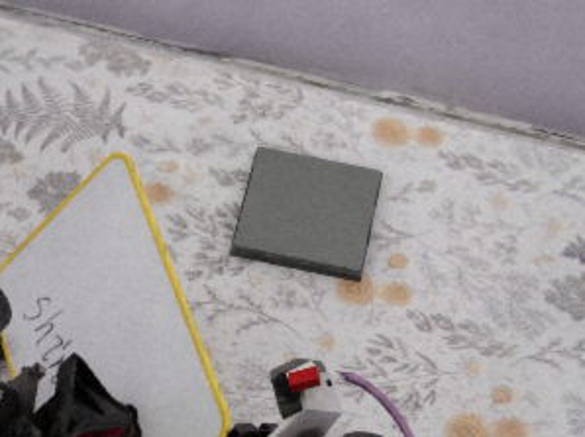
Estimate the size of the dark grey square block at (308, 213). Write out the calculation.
Actual size ~ 13.0 cm
Endpoints: (243, 200), (372, 227)
Apparent size = sqrt((372 - 243)**2 + (227 - 200)**2) = 132 px
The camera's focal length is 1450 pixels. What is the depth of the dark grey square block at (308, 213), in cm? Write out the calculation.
Depth = focal length * actual size / apparent size = 1450 * 13.0 / 132 = 142.8 cm
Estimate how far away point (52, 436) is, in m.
1.084
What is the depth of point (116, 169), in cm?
126.1
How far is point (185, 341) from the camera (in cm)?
117.3
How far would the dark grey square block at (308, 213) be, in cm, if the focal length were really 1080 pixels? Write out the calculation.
Depth = focal length * actual size / apparent size = 1080 * 13.0 / 132 = 106.4 cm
